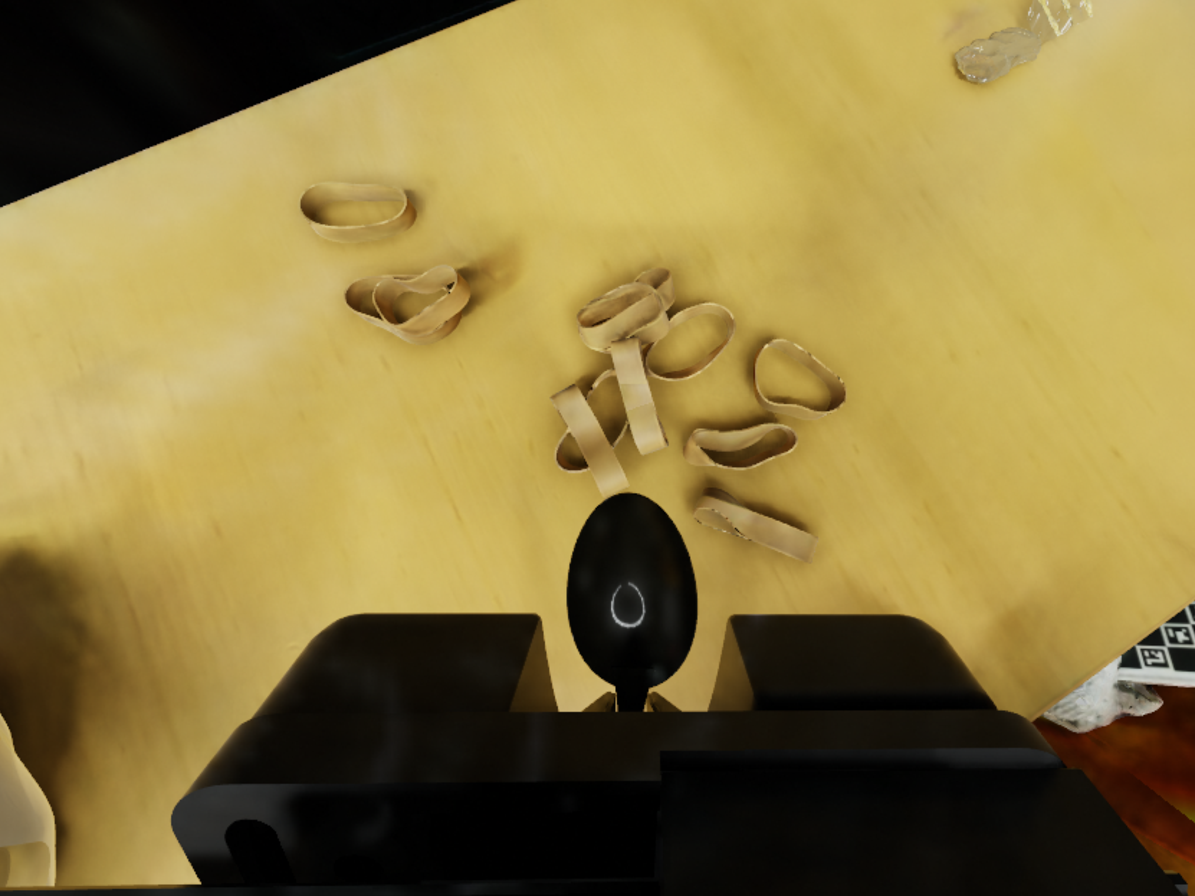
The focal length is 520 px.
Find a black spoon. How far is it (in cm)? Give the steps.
Location: (627, 538)
Edges: (566, 601), (697, 601)
Span in the image = 697 - 566 = 131 px
True span ≈ 3.5 cm
Distance = focal length * true span / span in the image = 520 * 3.5 / 131 = 13.9 cm
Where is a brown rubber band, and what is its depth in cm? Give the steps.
Location: (319, 190)
Edges: (355, 242), (358, 184)
Span in the image = sqrt((358 - 355)^2 + (242 - 184)^2) = 58 px
True span ≈ 2.8 cm
Distance = focal length * true span / span in the image = 520 * 2.8 / 58 = 25.1 cm
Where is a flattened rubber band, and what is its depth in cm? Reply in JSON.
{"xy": [577, 424], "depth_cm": 23.0}
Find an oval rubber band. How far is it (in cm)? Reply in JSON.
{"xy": [679, 374], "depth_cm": 24.9}
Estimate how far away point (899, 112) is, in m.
0.29
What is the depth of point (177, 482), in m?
0.23
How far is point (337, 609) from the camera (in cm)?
22.7
